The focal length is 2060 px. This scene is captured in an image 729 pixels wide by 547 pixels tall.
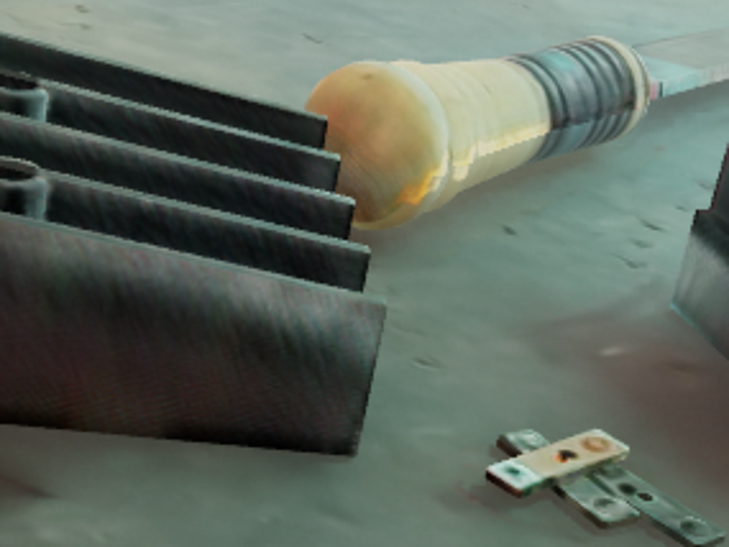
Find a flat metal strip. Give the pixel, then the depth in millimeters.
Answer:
(686, 522), 340 millimeters

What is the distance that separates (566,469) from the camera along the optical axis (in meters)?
0.346

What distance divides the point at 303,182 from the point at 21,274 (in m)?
0.080

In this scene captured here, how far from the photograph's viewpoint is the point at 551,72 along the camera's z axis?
467 millimetres

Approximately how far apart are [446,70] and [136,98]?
0.245 feet

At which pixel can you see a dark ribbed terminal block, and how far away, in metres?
(164, 241), 0.345 metres

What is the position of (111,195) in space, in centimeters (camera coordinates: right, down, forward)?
(-4.2, -1.3, 34.0)

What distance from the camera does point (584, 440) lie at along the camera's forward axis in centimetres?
35.7

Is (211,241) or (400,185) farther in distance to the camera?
(400,185)

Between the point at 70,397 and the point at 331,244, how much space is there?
52mm

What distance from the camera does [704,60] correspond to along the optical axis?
1.775ft

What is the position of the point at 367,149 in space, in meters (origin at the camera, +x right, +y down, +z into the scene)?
(0.000, -0.025, 0.421)

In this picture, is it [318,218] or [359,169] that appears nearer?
[318,218]

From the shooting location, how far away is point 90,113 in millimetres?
377

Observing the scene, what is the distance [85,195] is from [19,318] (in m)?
0.026

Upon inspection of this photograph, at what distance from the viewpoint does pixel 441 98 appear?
1.400 ft

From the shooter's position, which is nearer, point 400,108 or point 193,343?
point 193,343

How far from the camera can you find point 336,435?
34.2 cm

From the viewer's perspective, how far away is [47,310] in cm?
32.5
